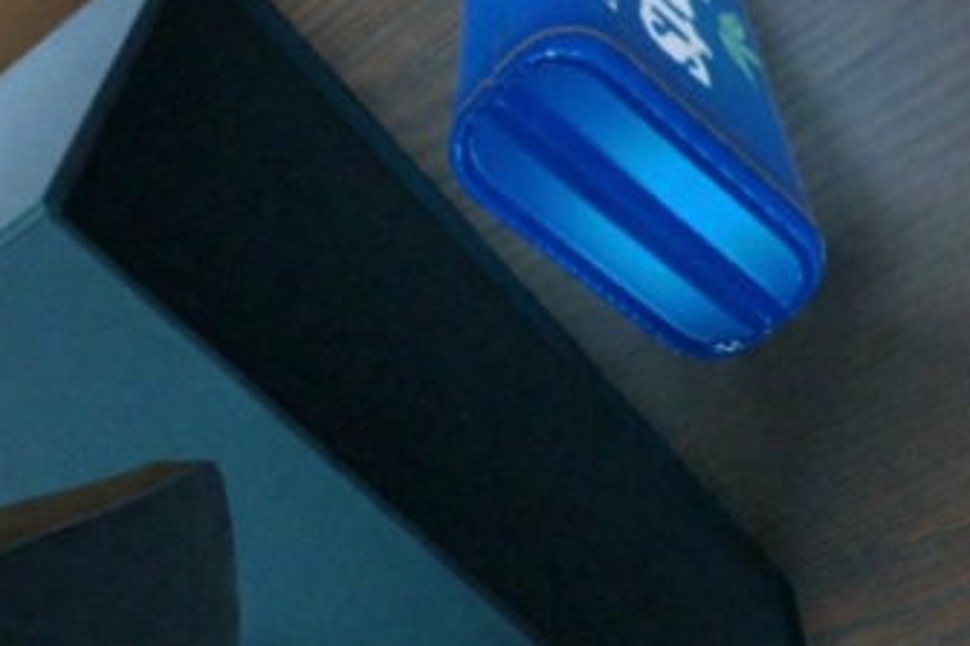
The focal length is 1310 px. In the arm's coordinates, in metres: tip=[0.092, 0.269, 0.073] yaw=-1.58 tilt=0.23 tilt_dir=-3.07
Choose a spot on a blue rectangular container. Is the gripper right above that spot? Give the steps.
Blue rectangular container: at (632, 198)
Where the gripper would land: (621, 138)
Gap right in the picture: about 0.001 m
Gap up in the picture: about -0.007 m
Picture right, in the arm's axes = (cos(yaw), sin(yaw)) = (cos(-1.58), sin(-1.58)) = (-0.009, -1.000)
Picture up, in the arm's axes = (-sin(yaw), cos(yaw)) = (1.000, -0.009)
Move = gap right * picture right + gap up * picture up = 0.001 * (-0.009, -1.000) + (-0.007) * (1.000, -0.009) = (-0.007, -0.001) m
Goal = tip + move = (0.092, 0.269) + (-0.007, -0.001) = (0.085, 0.268) m
Distance to move = sqrt((-0.007)^2 + (-0.001)^2) = 0.007 m
Lined up (within 0.02 m)? 0.007 < 0.02, so yes
